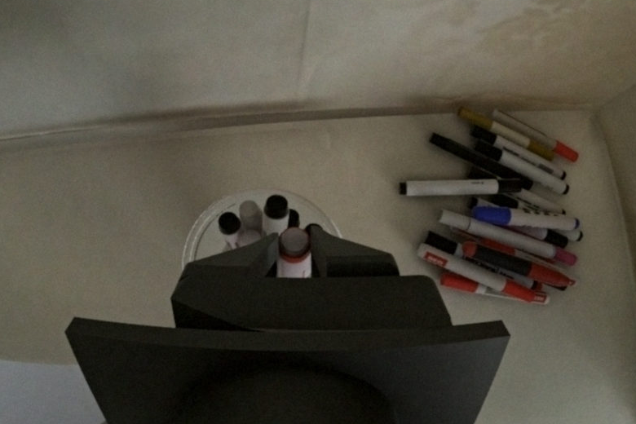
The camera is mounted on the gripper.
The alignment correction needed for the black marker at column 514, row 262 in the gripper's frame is 8.5 inches right and 4.8 inches down.
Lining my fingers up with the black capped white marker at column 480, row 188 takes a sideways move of 7.4 inches right.
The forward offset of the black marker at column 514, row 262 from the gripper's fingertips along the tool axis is 6.2 inches.
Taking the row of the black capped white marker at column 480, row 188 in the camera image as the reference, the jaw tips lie below it.
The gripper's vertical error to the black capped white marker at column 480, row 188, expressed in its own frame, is 2.5 inches down.
